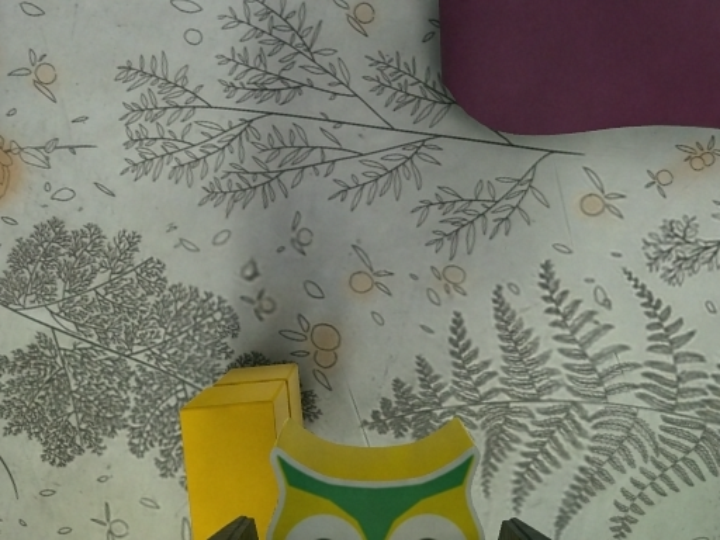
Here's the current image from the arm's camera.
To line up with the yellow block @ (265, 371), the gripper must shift left.
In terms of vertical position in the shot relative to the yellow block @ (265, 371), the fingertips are further down.
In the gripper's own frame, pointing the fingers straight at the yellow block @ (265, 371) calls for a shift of 3.6 cm left and 2.9 cm down.
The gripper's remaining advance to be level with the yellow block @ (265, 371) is 7.3 cm.
